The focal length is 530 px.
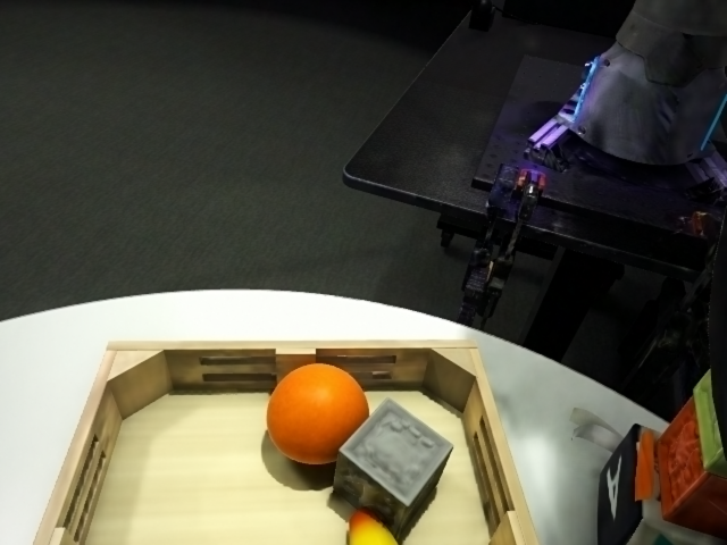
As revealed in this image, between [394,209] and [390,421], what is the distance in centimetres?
166.1

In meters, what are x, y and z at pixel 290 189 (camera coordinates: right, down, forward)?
(-0.281, -0.321, 2.024)

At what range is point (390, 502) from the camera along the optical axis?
0.326 metres

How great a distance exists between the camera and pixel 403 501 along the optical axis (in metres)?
0.313

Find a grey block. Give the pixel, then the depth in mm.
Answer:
(370, 467), 329 mm

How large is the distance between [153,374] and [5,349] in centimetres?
15.4

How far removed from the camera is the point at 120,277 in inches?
62.11

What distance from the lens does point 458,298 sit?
1.632 m

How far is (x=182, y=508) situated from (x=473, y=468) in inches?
8.15

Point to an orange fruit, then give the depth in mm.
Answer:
(302, 412), 344 mm

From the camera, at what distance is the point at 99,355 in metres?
0.448

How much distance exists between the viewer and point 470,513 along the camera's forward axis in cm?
36.6

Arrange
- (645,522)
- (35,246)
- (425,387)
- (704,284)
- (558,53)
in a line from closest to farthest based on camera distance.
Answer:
(645,522)
(425,387)
(704,284)
(558,53)
(35,246)

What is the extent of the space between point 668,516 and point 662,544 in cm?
2.0

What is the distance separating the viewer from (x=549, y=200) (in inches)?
22.92

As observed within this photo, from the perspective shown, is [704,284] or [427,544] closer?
[427,544]

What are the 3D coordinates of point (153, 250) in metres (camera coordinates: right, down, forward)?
(-0.670, -0.071, 1.685)

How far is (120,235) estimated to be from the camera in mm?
1727

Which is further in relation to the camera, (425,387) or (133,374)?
(425,387)
